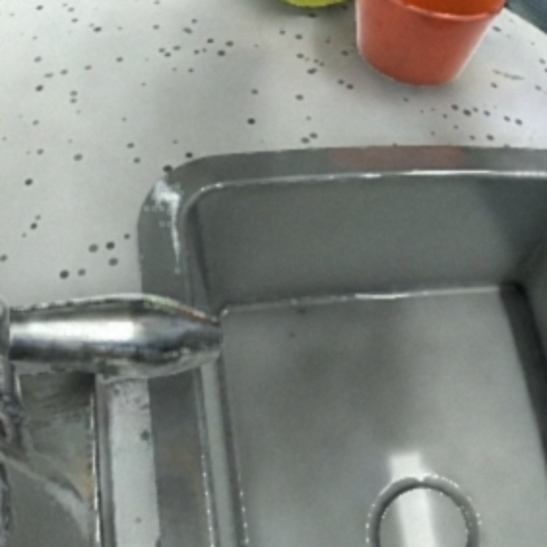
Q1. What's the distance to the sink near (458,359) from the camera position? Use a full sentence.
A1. The sink near (458,359) appears at a camera distance of 25.9 cm.

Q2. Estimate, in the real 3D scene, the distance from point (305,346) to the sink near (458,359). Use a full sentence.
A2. The Euclidean distance from point (305,346) to the sink near (458,359) measures 6.6 cm.

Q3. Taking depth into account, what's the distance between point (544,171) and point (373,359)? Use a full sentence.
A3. The straight-line distance between point (544,171) and point (373,359) is 10.2 cm.

